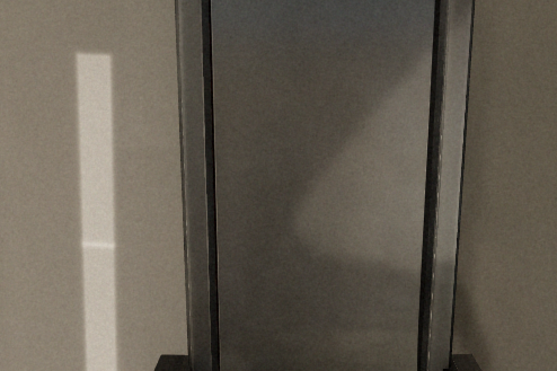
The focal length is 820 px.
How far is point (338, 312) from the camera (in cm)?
15.0
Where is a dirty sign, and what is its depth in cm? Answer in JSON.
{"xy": [369, 115], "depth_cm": 13.9}
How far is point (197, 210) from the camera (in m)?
0.143
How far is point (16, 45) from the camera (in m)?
0.214
